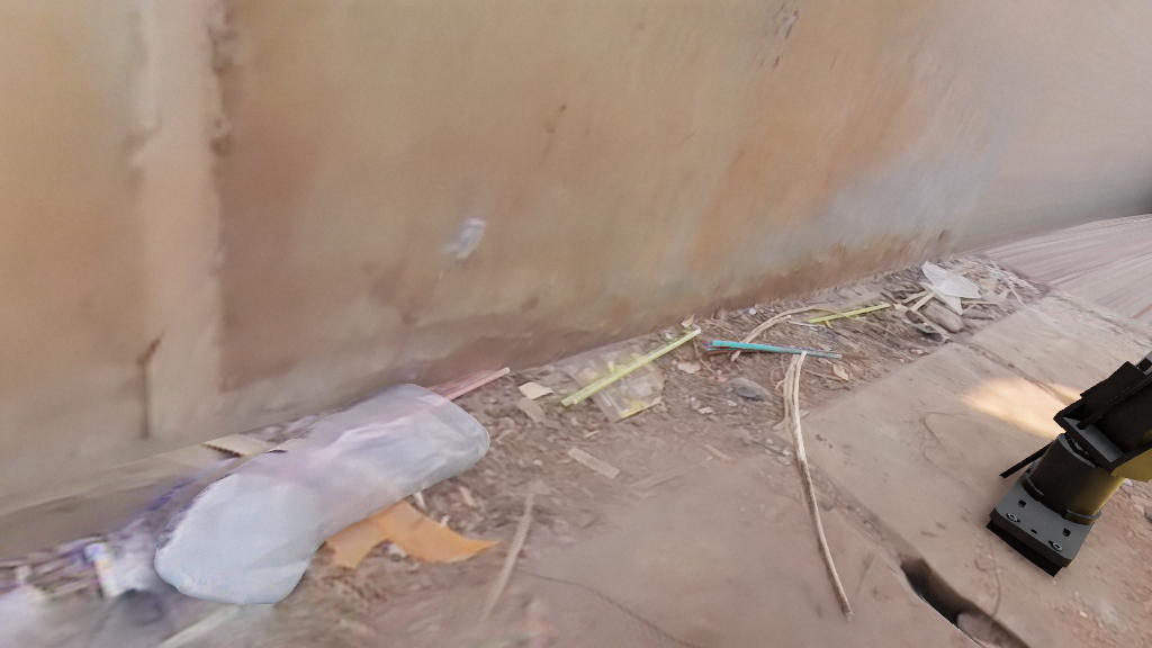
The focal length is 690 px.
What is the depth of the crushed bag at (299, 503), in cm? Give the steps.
Physical span ≈ 22.4 cm
Edge pixels: (177, 590), (447, 400)
Span in the image = √((447 - 177)² + (590 - 400)²) = 330 px
Distance = focal length × physical span / span in the image = 690 × 22.4 / 330 = 46.8 cm
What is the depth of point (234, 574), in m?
0.38
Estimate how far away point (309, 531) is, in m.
0.41
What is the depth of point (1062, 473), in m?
0.65
